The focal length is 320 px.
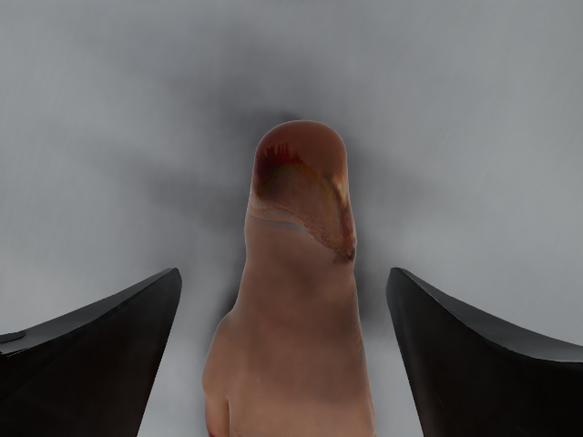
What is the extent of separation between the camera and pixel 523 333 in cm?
7.6

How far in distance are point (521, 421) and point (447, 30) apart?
0.15m

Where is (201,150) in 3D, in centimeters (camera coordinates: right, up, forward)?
(-4.4, 3.3, 15.9)

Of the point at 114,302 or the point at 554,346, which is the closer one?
the point at 554,346

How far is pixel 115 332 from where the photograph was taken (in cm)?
9.3

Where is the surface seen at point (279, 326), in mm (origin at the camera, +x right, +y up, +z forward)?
(-5, -42, 125)

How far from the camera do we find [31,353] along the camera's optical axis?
6.3 cm

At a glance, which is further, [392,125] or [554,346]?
[392,125]

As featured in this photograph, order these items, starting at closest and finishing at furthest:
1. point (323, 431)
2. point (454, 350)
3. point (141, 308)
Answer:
point (454, 350)
point (141, 308)
point (323, 431)

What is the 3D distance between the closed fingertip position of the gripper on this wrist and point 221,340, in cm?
4.8

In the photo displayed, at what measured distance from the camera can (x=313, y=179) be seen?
0.349ft

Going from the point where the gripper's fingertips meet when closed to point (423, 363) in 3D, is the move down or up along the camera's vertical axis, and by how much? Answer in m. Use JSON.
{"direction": "down", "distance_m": 0.028}

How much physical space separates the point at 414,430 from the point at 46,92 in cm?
26.7

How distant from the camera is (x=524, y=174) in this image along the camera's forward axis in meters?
0.16

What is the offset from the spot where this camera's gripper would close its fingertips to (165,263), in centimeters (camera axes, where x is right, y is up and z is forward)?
(-6.4, -0.5, 3.2)

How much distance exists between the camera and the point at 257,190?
116mm

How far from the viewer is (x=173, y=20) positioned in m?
0.15

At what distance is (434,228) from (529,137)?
62mm

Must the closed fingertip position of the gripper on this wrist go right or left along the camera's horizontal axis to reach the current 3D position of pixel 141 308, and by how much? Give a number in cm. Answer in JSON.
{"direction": "left", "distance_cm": 4.7}

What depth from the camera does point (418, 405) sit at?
0.368ft

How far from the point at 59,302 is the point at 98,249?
0.126 ft

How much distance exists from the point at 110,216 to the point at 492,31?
0.671 ft

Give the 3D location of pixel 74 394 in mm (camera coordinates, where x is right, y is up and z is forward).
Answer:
(-50, -41, 75)

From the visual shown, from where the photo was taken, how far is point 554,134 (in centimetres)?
15.8

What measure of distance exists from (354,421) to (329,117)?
0.449ft

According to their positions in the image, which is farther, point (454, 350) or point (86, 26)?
point (86, 26)

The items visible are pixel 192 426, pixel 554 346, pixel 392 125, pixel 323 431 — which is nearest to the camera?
pixel 554 346
